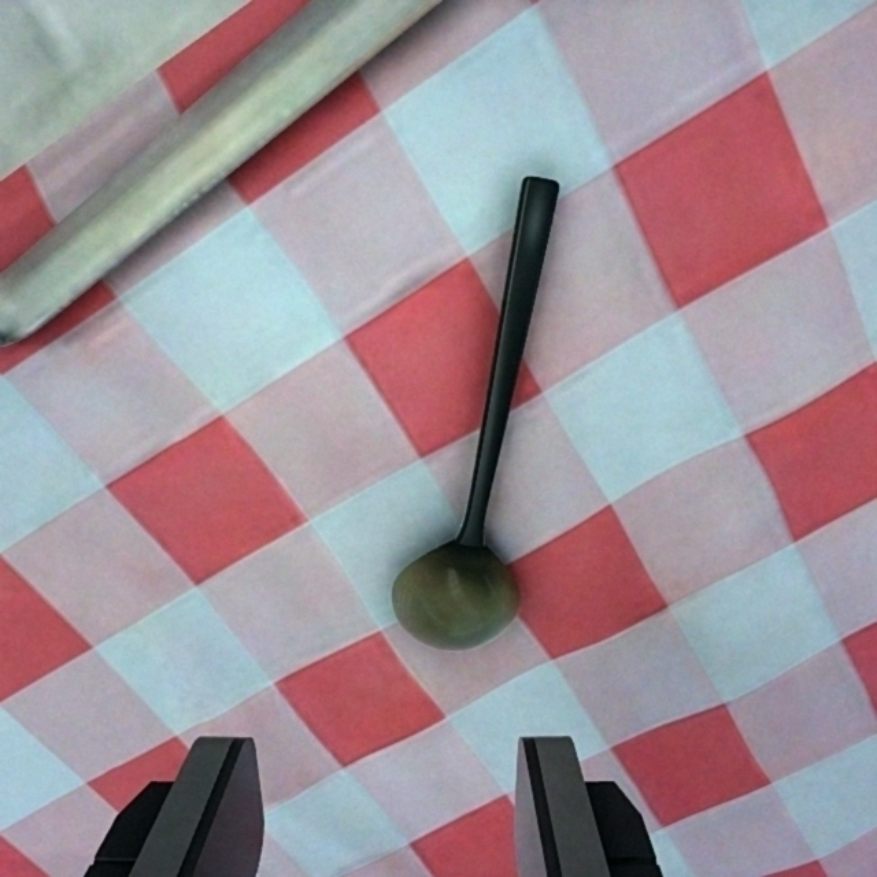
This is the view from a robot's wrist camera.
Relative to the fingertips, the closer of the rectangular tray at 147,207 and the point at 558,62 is the rectangular tray at 147,207.
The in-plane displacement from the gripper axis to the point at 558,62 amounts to 4 centimetres right and 11 centimetres up.
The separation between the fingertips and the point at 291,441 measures 11 centimetres.
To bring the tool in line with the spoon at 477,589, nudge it right.
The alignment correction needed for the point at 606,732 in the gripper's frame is 6 centimetres right and 9 centimetres down.
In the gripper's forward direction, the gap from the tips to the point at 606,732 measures 10 centimetres.
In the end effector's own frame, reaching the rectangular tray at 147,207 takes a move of 6 centimetres left, 8 centimetres up and 9 centimetres forward.
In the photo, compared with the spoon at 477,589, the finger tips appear lower.
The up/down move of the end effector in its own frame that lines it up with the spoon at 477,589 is 2 centimetres down.
